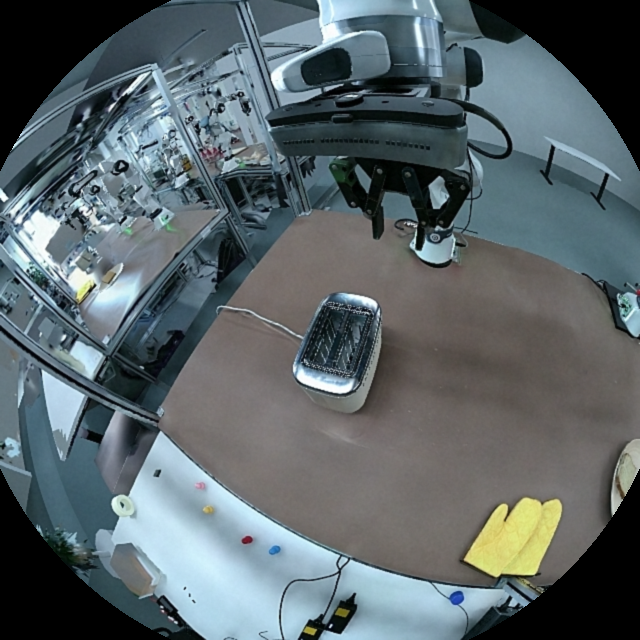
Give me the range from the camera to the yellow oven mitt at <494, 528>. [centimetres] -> 31.4 cm
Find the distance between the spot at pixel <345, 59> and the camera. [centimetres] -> 8.1 cm
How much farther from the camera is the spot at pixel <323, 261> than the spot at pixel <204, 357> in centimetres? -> 14.2 cm
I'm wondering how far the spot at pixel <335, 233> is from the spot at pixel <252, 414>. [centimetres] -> 80.4 cm
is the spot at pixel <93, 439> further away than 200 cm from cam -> no
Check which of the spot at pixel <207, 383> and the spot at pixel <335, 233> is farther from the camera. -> the spot at pixel <335, 233>
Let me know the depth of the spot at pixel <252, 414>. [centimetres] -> 64.7 cm
